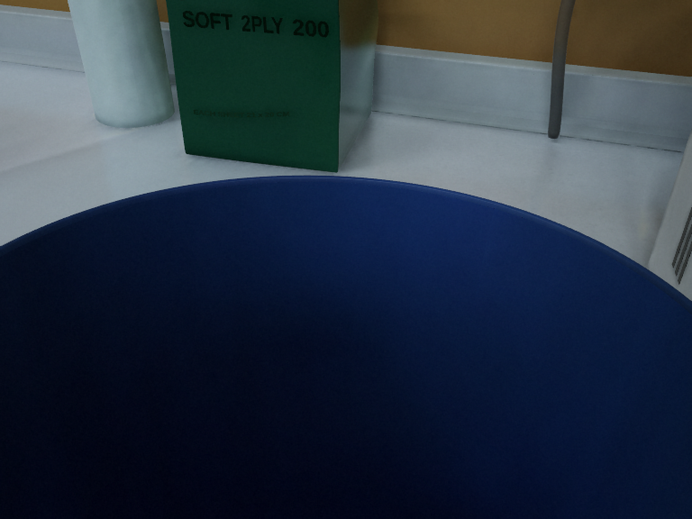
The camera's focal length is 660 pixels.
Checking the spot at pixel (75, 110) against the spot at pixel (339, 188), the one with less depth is the spot at pixel (339, 188).
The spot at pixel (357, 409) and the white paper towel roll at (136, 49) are 44.1 cm apart.
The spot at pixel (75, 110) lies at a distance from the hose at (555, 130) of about 38.8 cm.
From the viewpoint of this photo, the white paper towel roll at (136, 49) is 49.1 cm away.
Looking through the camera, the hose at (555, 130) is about 50.1 cm away.
